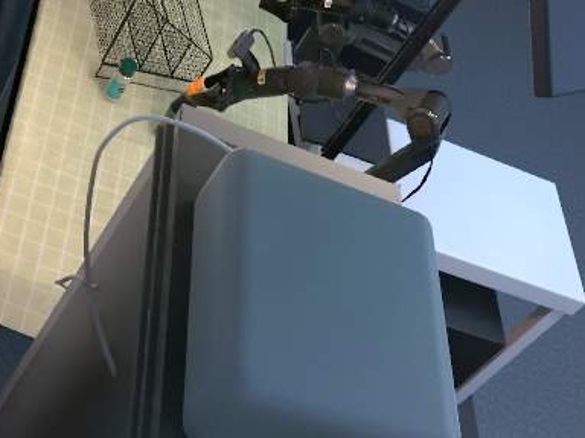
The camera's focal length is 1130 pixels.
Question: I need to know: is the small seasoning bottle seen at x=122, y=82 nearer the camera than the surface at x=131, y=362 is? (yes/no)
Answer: No.

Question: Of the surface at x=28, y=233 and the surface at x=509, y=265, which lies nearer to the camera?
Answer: The surface at x=28, y=233.

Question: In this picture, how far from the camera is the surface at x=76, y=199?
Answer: 212 centimetres.

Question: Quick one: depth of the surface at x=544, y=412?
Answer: 360 centimetres.

